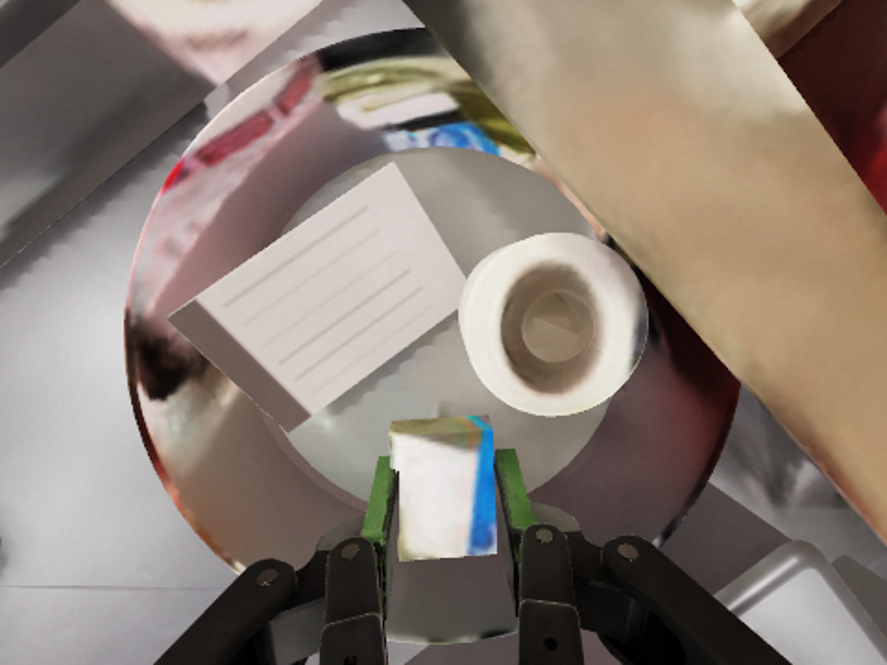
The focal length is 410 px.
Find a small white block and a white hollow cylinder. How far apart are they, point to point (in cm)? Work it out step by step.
Small white block: at (437, 488), depth ≈ 14.1 cm
White hollow cylinder: at (536, 294), depth ≈ 12.6 cm
Difference across the image ≈ 7.2 cm
Depth difference = 14.1 - 12.6 = 1.5 cm
Straight-line distance = sqrt(difference across the image^2 + depth difference^2) = sqrt(7.2^2 + 1.5^2) = 7.4 cm
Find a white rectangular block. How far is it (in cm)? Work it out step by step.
Pixel: (364, 289)
Edges: (225, 376), (437, 231)
Span in pixels = sqrt((437 - 225)^2 + (376 - 231)^2) = 257 px
Actual span ≈ 9.3 cm
Distance = focal length * actual span / span in pixels = 410 * 9.3 / 257 = 14.8 cm
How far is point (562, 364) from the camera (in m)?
0.13
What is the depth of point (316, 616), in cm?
9.8
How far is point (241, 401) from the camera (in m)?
0.18
